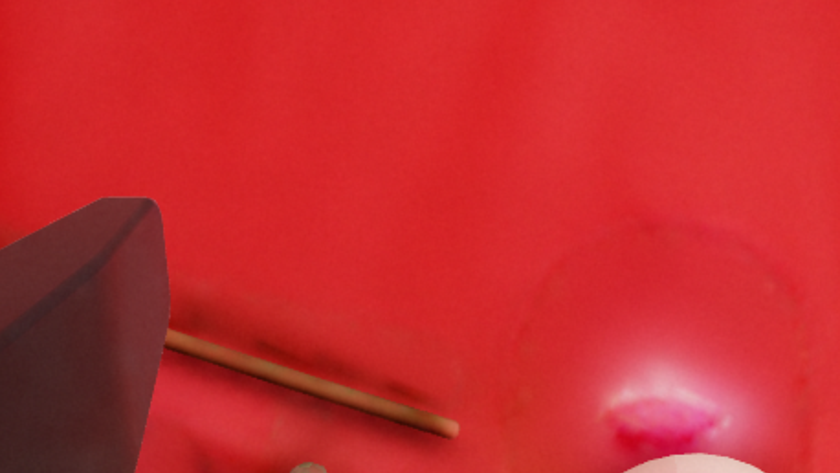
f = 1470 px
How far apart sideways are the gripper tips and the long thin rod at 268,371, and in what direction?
Should be 0.043 metres left.

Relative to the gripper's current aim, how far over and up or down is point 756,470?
It needs 0.021 metres right and 0.067 metres down.

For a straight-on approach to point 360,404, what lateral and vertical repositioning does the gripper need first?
0.031 metres left and 0.057 metres down in the gripper's own frame.

